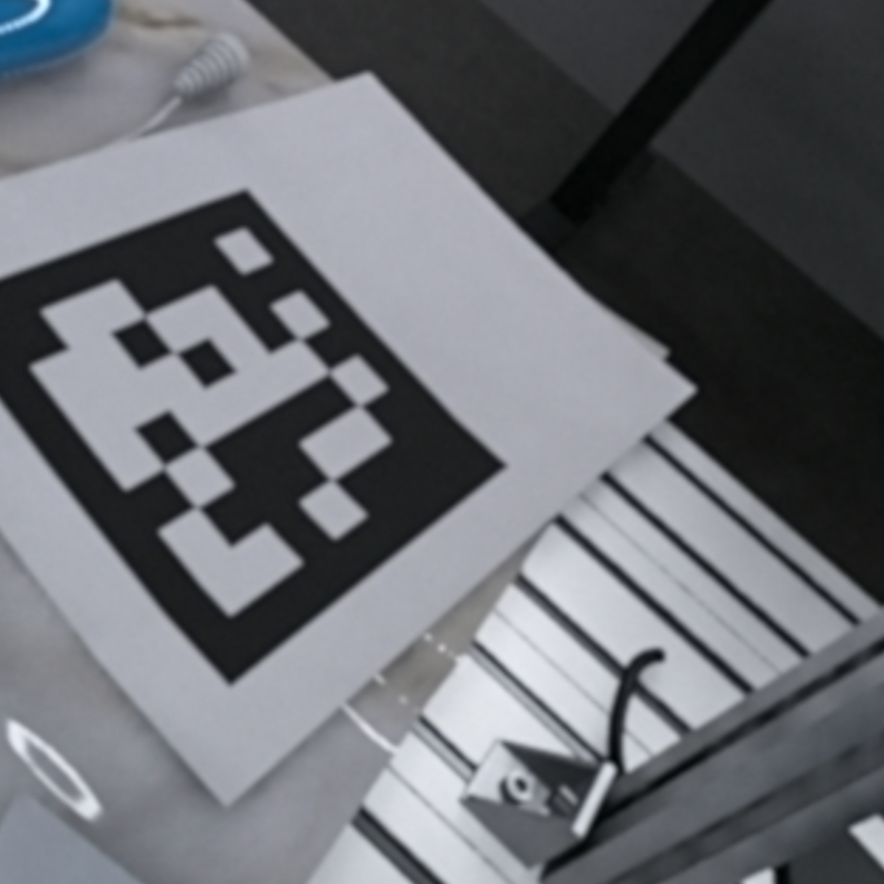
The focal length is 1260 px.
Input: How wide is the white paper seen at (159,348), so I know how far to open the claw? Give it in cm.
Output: about 21.8 cm
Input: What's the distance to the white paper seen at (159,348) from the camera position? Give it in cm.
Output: about 44.7 cm
